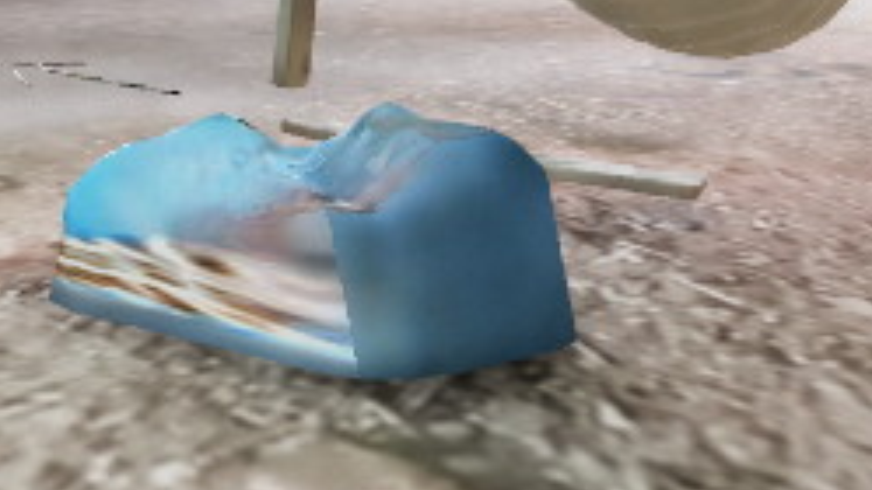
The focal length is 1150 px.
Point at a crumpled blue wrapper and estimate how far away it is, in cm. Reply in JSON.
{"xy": [194, 208], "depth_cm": 21.3}
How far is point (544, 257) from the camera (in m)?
0.217
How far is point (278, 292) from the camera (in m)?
0.203
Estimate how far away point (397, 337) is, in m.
0.202
